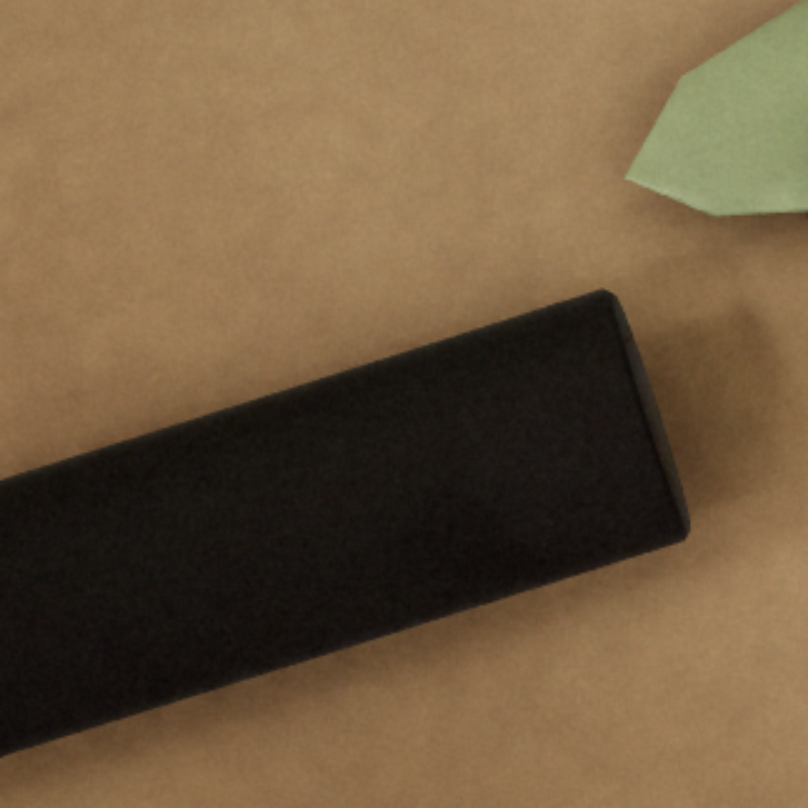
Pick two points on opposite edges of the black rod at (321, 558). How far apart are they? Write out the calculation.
Actual size ≈ 2.3 cm
Edge pixels: (270, 395), (350, 647)
Size in pixels = √((350 − 270)² + (647 − 395)²) = 264 px
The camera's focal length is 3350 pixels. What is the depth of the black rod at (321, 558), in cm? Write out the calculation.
Depth = focal length × actual size / size in pixels = 3350 × 2.3 / 264 = 29.2 cm
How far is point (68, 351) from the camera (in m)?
0.33
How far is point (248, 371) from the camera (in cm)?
33.0
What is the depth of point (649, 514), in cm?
28.7
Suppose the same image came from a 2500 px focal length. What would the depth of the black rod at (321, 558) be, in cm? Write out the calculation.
Depth = focal length × actual size / size in pixels = 2500 × 2.3 / 264 = 21.8 cm
